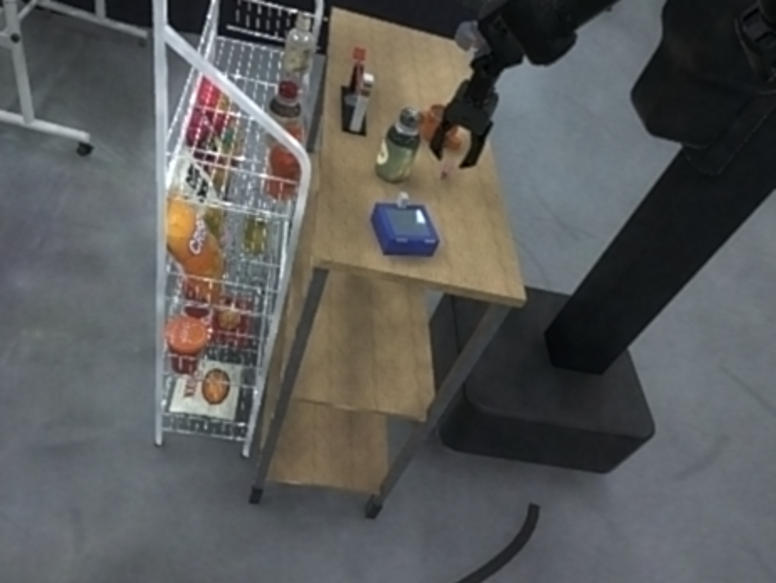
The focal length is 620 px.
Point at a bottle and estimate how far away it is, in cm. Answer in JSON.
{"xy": [392, 152], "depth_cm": 113.9}
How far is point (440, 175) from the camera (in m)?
1.253
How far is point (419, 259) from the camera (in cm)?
107.0
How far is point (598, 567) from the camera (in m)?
1.866
